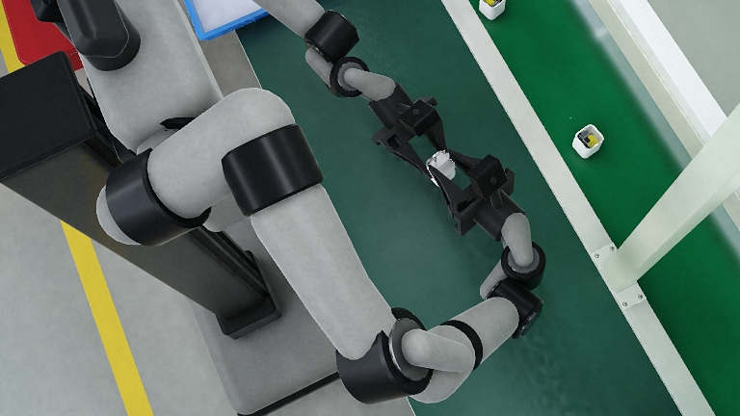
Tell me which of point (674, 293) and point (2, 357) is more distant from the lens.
Point (2, 357)
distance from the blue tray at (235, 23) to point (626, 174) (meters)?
0.71 meters
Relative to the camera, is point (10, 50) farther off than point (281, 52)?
Yes
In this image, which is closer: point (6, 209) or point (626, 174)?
Point (626, 174)
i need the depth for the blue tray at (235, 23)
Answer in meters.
1.37 meters
